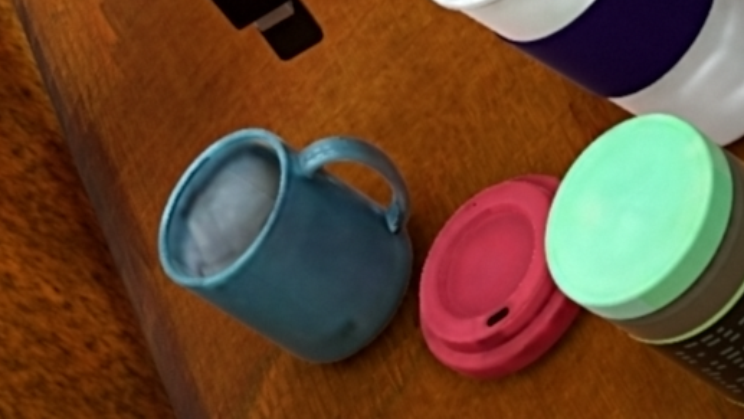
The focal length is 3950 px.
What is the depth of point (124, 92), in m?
2.07
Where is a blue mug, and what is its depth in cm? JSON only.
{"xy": [298, 241], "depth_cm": 173.9}
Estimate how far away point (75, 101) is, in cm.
210.9
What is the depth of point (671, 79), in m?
1.65
